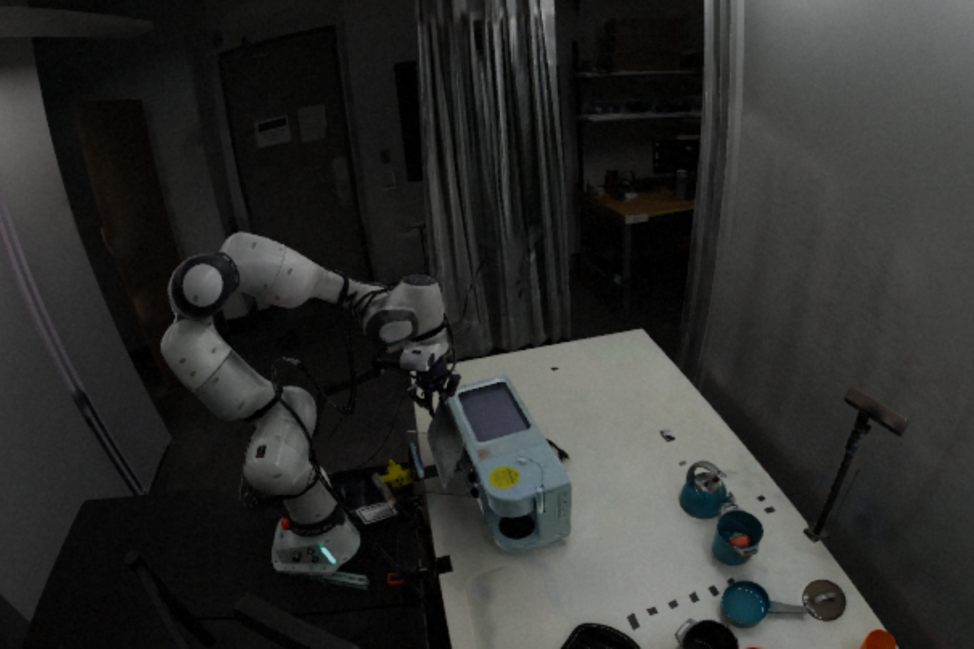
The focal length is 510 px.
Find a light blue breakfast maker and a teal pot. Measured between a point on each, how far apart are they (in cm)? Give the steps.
Light blue breakfast maker: pixel (526, 519), depth ≈ 116.7 cm
Teal pot: pixel (738, 516), depth ≈ 108.2 cm
Gap in the image plane ≈ 50.1 cm
Depth gap = 116.7 - 108.2 = 8.5 cm
Distance = √(gap in the image plane² + depth gap²) = √(50.1² + 8.5²) = 50.8 cm
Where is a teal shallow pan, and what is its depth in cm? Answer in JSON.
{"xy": [740, 608], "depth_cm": 94.0}
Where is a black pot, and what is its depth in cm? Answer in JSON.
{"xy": [709, 643], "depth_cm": 87.7}
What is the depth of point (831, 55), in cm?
95.5
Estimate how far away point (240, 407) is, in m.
0.801
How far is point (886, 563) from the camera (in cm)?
110.9
